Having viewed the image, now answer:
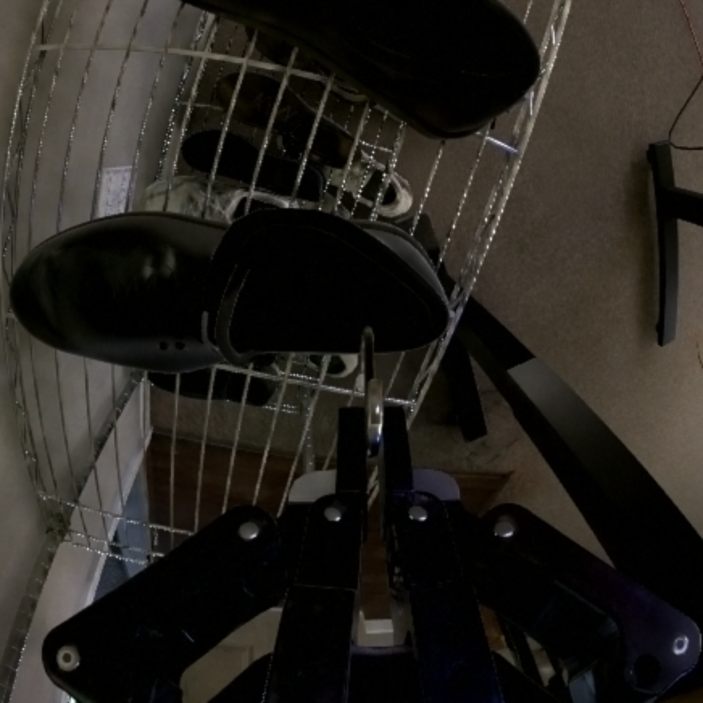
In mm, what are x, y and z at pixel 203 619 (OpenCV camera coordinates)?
(-31, 56, 65)

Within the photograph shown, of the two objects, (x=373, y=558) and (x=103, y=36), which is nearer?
(x=103, y=36)

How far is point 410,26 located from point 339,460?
0.246 m

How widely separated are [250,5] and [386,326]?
0.757 ft

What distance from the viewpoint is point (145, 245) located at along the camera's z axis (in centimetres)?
19.9

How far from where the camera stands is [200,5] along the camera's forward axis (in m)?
0.173

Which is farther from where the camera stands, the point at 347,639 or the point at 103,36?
the point at 103,36

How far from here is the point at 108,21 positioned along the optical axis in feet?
0.946

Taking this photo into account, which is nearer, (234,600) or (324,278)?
(234,600)

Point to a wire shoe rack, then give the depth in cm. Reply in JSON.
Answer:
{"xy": [16, 634], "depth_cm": 24.6}

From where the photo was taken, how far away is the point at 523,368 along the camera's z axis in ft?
1.585

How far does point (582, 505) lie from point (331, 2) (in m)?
0.474

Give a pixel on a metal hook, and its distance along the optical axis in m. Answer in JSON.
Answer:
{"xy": [374, 400], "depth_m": 0.103}

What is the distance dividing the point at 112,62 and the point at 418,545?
0.584 metres

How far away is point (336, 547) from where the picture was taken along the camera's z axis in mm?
72

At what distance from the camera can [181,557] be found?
0.222 feet

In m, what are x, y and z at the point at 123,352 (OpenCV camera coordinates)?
(-0.150, 0.001, 0.231)

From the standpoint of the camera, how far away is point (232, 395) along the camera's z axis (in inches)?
30.85

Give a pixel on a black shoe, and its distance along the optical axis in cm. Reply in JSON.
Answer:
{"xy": [307, 294], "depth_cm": 26.1}

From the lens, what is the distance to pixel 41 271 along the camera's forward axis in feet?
0.656
